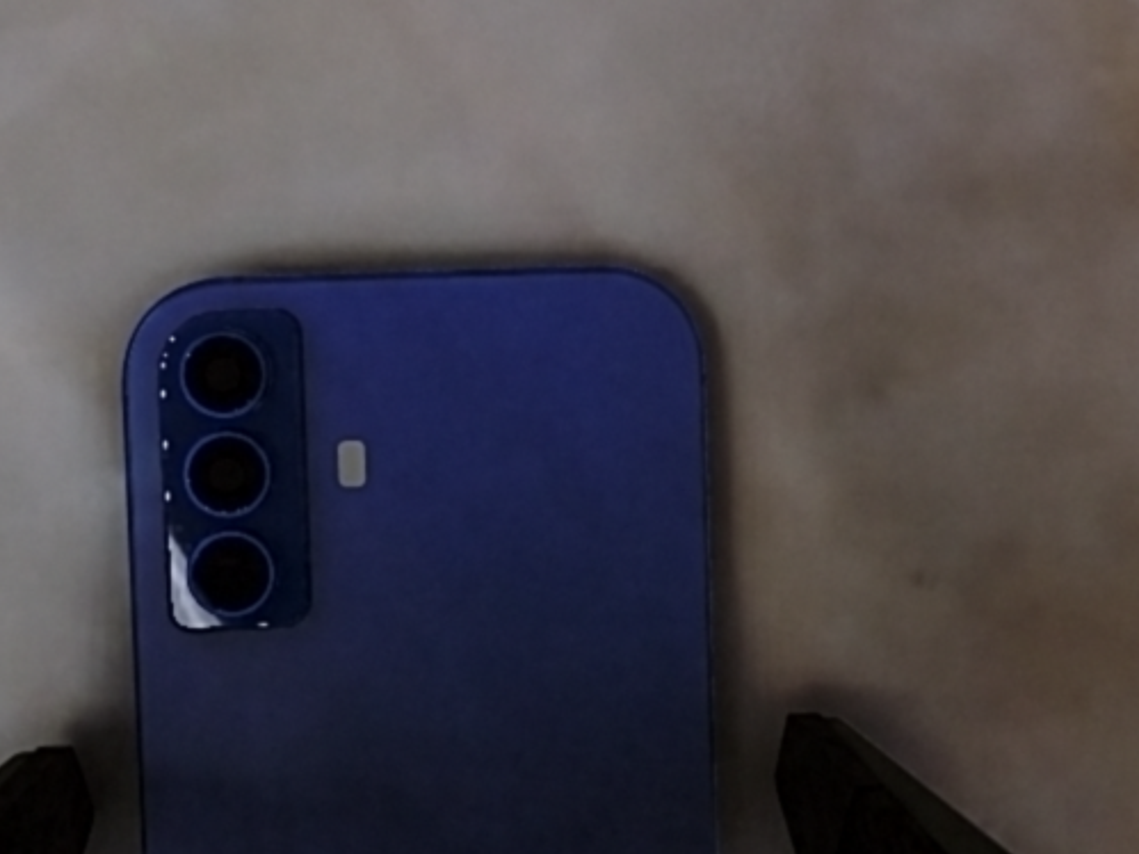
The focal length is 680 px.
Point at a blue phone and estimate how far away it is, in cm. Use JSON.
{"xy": [439, 683], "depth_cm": 8.4}
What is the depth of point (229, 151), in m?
0.090
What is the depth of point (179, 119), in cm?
9.0
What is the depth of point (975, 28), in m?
0.093
